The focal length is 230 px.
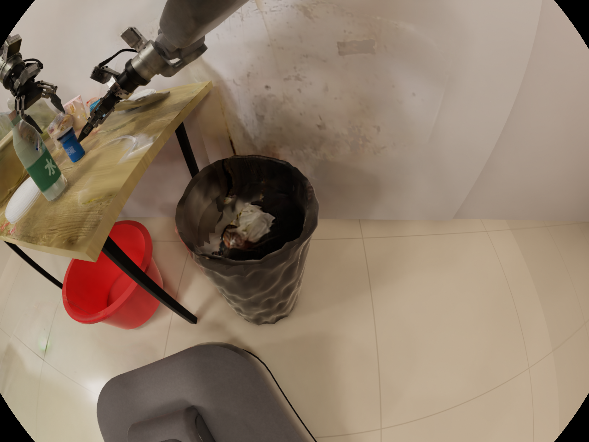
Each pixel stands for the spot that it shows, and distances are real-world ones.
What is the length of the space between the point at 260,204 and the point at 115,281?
2.695 feet

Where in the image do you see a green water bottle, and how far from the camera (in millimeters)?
(38, 153), 215 millimeters

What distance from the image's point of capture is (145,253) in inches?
27.37

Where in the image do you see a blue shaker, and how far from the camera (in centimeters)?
(69, 147), 33.1 centimeters

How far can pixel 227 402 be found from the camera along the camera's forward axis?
0.414m

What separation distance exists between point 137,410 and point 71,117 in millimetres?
869

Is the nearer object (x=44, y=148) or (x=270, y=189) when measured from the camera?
(x=44, y=148)

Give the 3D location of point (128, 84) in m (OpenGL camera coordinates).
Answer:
(-0.322, 0.264, -0.321)

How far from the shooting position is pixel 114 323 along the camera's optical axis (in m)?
0.620

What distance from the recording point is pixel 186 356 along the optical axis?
1.601ft

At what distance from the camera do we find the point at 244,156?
760 millimetres

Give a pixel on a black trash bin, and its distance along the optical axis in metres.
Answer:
(270, 207), 0.744 metres

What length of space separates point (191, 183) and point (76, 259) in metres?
0.663

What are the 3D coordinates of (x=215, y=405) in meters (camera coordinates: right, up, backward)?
(-0.184, -0.428, -0.405)

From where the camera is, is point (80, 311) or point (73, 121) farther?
point (80, 311)

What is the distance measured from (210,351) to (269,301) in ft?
0.723

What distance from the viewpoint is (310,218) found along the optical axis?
53.8 cm

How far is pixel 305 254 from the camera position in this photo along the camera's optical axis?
64.5 cm

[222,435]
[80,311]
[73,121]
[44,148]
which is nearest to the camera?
[44,148]

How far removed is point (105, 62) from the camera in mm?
266
